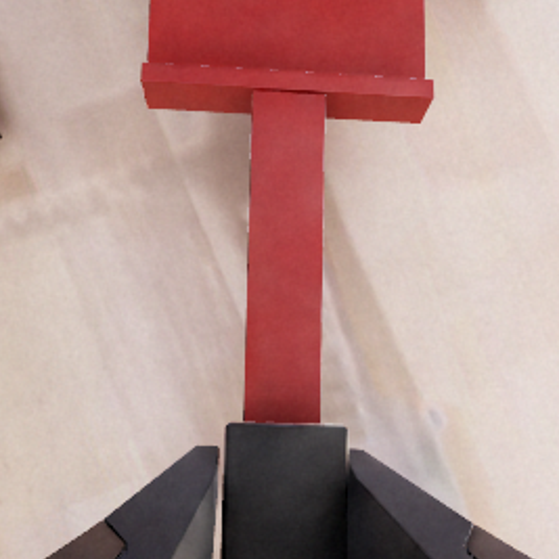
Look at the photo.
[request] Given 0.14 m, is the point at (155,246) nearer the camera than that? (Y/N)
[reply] N
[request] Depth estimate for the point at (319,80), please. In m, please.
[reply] around 0.125 m
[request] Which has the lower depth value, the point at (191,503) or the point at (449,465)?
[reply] the point at (191,503)
